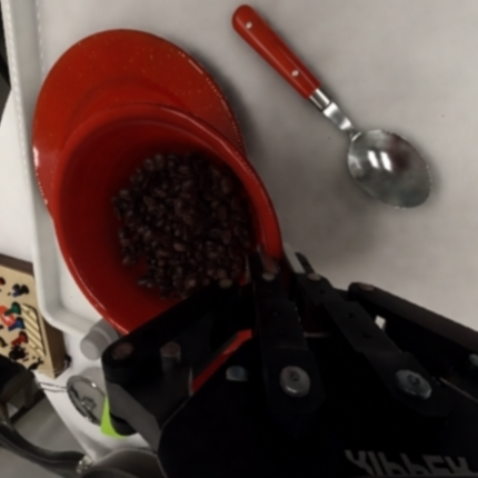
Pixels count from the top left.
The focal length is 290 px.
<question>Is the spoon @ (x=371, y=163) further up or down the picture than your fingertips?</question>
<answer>Up</answer>
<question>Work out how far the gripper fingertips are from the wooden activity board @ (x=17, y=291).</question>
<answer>Approx. 40.2 centimeters</answer>
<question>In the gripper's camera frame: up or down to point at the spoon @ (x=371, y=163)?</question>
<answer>Up</answer>
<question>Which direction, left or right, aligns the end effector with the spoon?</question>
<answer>Right</answer>
